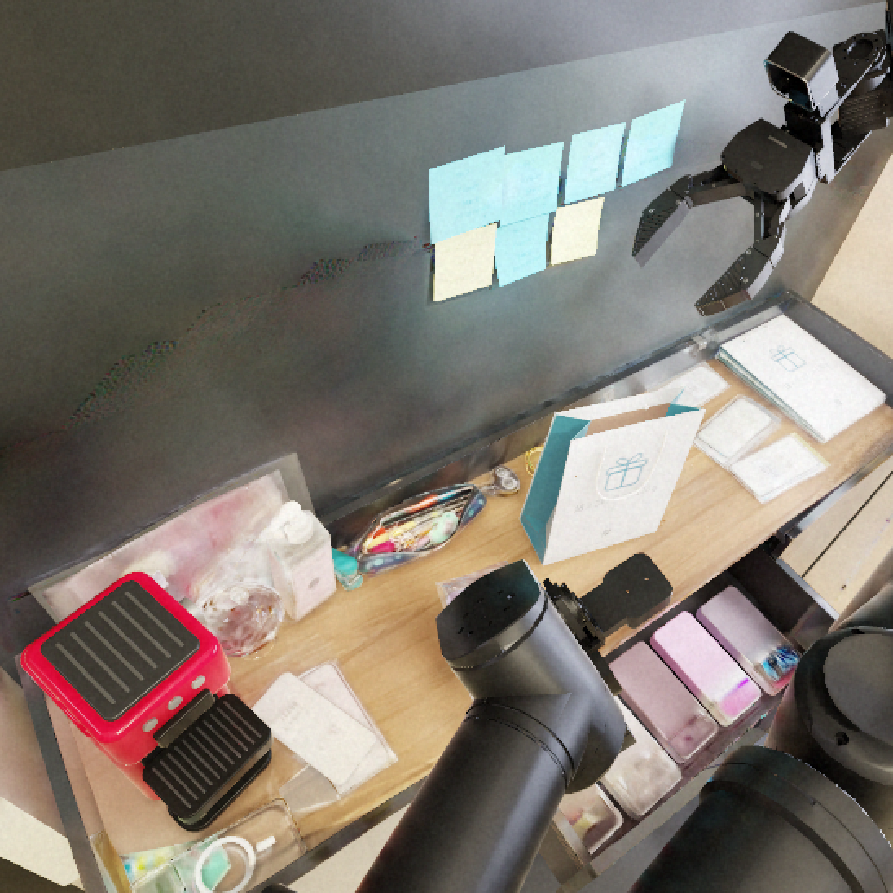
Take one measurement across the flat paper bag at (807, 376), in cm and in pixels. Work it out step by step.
Physical span ~ 24.1 cm
Opposite edges: (753, 329), (856, 418)
Apparent span = sqrt((856 - 753)**2 + (418 - 329)**2) = 136 px
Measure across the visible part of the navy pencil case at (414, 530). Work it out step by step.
Physical span ~ 8.4 cm
Opposite edges: (402, 500), (424, 555)
Apparent span = sqrt((424 - 402)**2 + (555 - 500)**2) = 59 px
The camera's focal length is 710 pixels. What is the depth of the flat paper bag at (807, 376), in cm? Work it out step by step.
Distance = focal length * physical span / apparent span = 710 * 24.1 / 136 = 125.8 cm
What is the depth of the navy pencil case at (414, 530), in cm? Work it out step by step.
Distance = focal length * physical span / apparent span = 710 * 8.4 / 59 = 101.1 cm
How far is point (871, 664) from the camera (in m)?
0.361
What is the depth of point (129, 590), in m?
0.589
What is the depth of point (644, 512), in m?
0.969
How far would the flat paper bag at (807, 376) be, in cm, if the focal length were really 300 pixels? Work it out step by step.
Distance = focal length * physical span / apparent span = 300 * 24.1 / 136 = 53.2 cm
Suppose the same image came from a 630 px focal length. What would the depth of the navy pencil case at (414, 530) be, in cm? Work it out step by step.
Distance = focal length * physical span / apparent span = 630 * 8.4 / 59 = 89.7 cm
